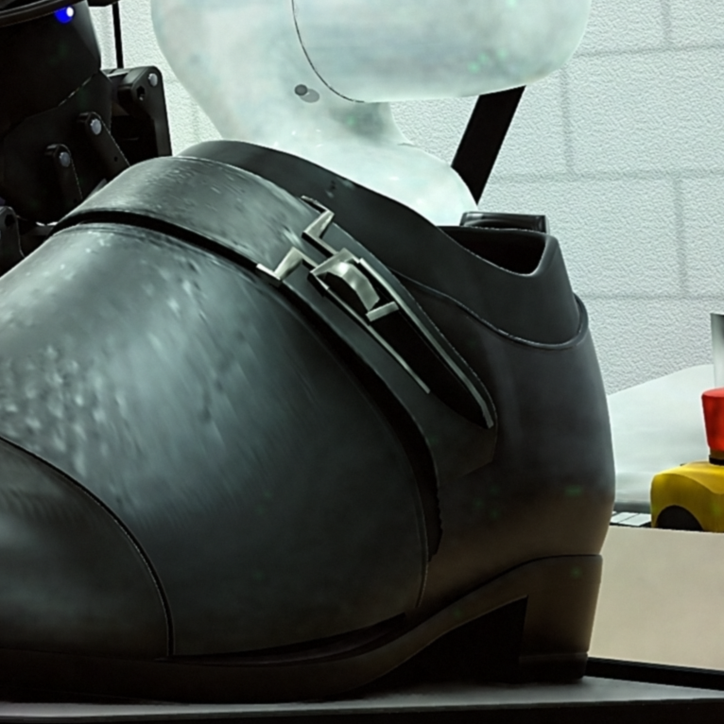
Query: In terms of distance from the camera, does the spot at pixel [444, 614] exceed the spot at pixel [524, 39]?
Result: No
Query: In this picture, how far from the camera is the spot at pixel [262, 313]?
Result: That's 44 cm.
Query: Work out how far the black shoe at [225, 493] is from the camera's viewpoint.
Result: It's about 40 cm away.
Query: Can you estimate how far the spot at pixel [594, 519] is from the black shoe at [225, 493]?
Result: About 13 cm, straight-line.
